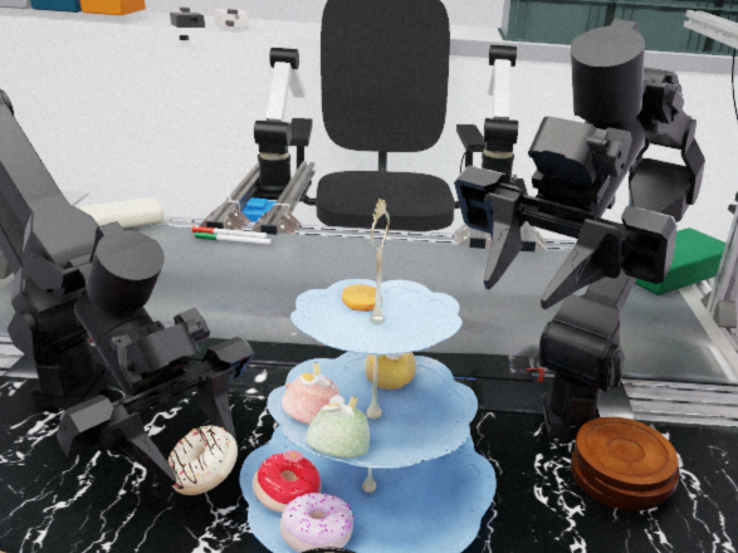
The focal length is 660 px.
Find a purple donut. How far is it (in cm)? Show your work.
Location: (319, 531)
Opposite edges: (280, 525), (354, 516)
Size in the image = √((354 − 280)² + (525 − 516)²) = 75 px
Actual size ≈ 6.9 cm
Distance from the camera = focal length × actual size ÷ size in the image = 660 × 6.9 ÷ 75 = 60.7 cm
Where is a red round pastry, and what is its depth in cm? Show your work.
Location: (296, 476)
Opposite edges: (255, 494), (314, 465)
Size in the image = √((314 − 255)² + (494 − 465)²) = 66 px
Actual size ≈ 6.4 cm
Distance from the camera = focal length × actual size ÷ size in the image = 660 × 6.4 ÷ 66 = 64.0 cm
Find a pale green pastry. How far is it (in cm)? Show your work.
Location: (326, 431)
Opposite edges: (309, 426), (368, 426)
Size in the image = 368 − 309 = 59 px
Actual size ≈ 5.1 cm
Distance from the camera = focal length × actual size ÷ size in the image = 660 × 5.1 ÷ 59 = 57.1 cm
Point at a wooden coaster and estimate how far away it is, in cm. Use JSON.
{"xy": [653, 466], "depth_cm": 71.1}
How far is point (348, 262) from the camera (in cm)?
118.9
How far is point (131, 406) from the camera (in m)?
0.622
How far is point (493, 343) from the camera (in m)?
0.979
